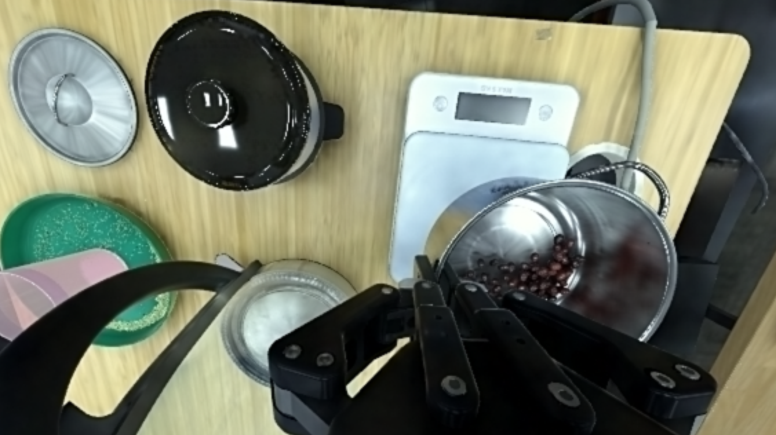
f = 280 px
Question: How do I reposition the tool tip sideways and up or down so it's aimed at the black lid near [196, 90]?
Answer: That's 15.0 cm left and 10.6 cm up.

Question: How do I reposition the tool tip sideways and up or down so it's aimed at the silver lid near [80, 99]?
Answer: That's 32.0 cm left and 11.4 cm up.

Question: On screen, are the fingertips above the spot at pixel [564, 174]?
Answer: No.

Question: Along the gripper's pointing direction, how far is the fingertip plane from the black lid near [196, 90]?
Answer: About 4.0 cm.

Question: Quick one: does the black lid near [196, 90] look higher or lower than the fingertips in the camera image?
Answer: In the camera image, the black lid near [196, 90] appears higher than the fingertips.

